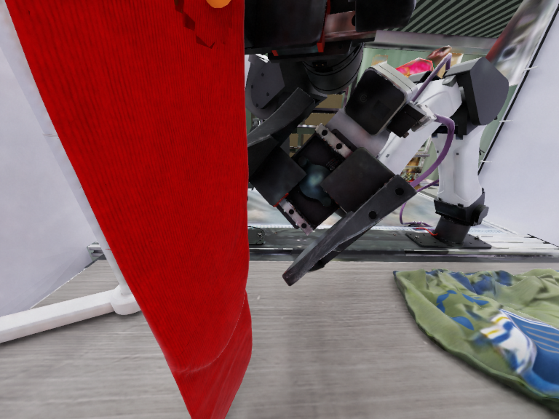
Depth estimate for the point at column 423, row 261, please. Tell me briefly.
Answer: Approximately 43.6 centimeters.
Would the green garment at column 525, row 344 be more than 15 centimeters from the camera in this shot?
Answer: Yes.
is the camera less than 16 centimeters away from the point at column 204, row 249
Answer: Yes.
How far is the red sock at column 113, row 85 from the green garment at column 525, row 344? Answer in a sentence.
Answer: The distance is about 39.6 centimeters.
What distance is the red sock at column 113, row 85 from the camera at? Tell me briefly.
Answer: About 3.8 centimeters.
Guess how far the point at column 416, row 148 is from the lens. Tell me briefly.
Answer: About 28.0 centimeters from the camera.
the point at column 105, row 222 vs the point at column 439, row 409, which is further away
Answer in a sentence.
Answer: The point at column 439, row 409 sits farther back.
